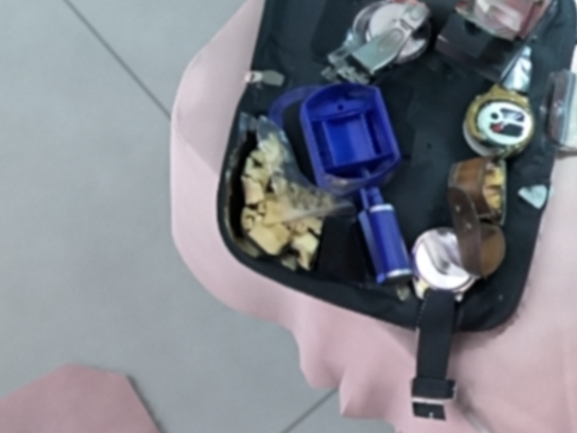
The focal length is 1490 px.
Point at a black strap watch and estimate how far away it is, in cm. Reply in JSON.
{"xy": [435, 250], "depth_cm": 82.6}
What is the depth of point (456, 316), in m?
0.823
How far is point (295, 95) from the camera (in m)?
0.862
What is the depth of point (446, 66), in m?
0.877
